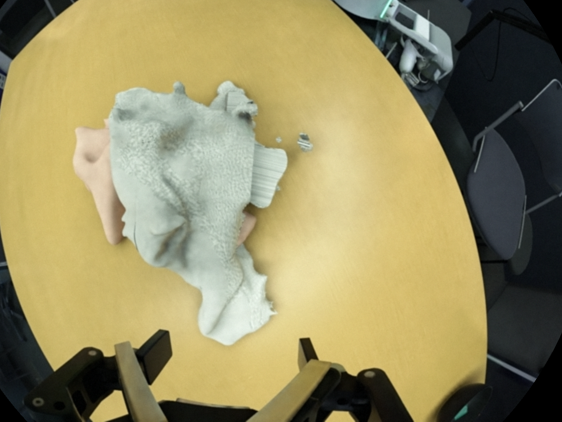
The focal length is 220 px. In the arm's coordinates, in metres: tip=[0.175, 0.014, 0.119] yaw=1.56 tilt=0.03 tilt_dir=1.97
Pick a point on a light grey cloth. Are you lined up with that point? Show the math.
Light grey cloth: pixel (164, 137)
Spot straight below the gripper: (243, 298)
Error right in the image ≈ -0.057 m
Error up in the image ≈ 0.147 m
Image right, in the arm's axes = (cos(yaw), sin(yaw)) = (cos(1.56), sin(1.56)) = (0.011, 1.000)
Image up, in the arm's axes = (-sin(yaw), cos(yaw)) = (-1.000, 0.011)
Move = error right × image right + error up × image up = -0.057 × (0.011, 1.000) + 0.147 × (-1.000, 0.011) = (-0.148, -0.055) m
Target = tip + move = (0.175, 0.014) + (-0.148, -0.055) = (0.027, -0.041) m
Length of the move = √((-0.148)² + (-0.055)²) = 0.158 m
Lined up (within 0.02 m)? 0.158 ≥ 0.02, so no
